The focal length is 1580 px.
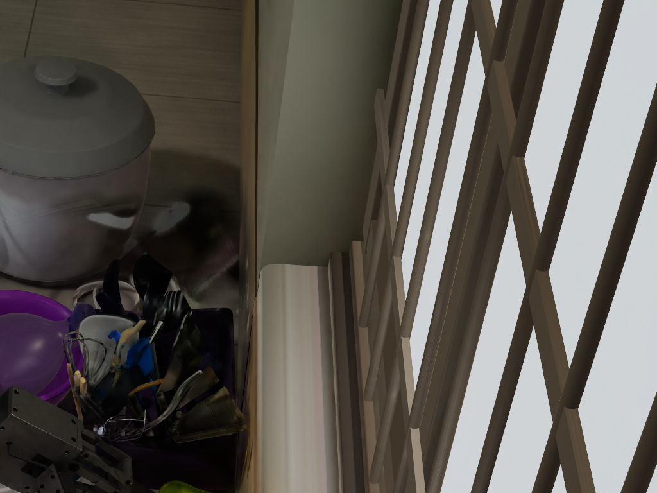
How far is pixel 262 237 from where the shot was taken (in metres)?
1.545

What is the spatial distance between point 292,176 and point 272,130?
69mm

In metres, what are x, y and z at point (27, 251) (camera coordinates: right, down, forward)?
(-0.345, 0.006, 1.812)

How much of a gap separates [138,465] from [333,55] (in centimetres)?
49.3

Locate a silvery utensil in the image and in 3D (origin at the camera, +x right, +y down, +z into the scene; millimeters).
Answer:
[184, 386], at (-140, 136, 1528)

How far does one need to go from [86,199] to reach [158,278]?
158 millimetres

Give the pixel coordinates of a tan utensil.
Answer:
(137, 327)

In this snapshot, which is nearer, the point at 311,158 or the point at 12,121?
the point at 311,158

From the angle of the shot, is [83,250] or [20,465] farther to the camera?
[83,250]

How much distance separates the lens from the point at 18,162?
1.734 m

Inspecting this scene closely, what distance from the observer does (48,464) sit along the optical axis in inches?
58.16

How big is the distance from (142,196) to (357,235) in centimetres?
43.3

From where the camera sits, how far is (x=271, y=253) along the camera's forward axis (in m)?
1.525

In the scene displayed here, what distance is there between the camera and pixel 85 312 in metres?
1.662

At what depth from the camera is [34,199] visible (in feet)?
5.774

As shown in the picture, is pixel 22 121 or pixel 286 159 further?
pixel 22 121

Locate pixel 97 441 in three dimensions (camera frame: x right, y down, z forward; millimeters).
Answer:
(-222, 187, 1514)

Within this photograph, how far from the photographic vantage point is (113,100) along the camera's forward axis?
180.4cm

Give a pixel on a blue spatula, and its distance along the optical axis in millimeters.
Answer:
(147, 365), 1560 millimeters

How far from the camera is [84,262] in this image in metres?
1.845
